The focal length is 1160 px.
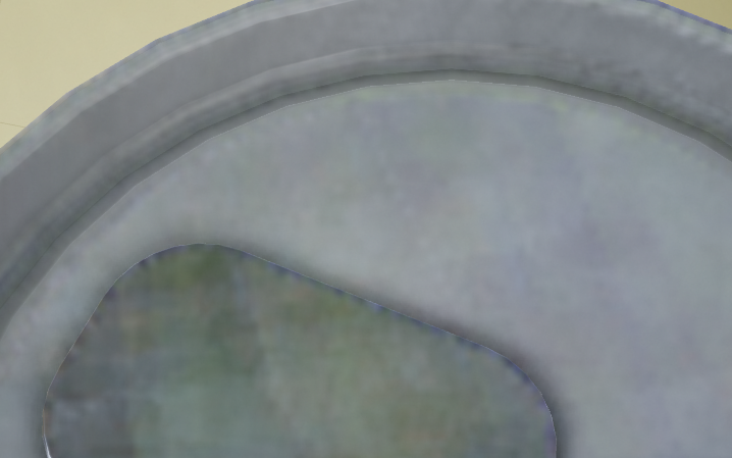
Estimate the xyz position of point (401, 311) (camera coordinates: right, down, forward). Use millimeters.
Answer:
(2, 4, 56)

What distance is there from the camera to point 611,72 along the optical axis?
0.210 feet

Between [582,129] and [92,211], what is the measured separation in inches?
1.04

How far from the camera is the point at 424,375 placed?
2.10 inches

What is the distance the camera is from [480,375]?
0.174ft

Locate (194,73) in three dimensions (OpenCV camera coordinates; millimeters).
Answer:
(-9, -8, 63)

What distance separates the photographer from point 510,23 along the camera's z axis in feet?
0.209

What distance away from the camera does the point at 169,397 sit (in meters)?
0.054

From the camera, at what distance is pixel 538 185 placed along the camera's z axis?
0.194ft

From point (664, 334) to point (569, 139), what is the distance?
12mm

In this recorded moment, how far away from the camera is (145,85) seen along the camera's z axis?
6.2cm

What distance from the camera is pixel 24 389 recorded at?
0.055 m

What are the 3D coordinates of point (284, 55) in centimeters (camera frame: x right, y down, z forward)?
(-0.4, -1.0, 6.4)

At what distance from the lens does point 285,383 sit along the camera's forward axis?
0.176 feet
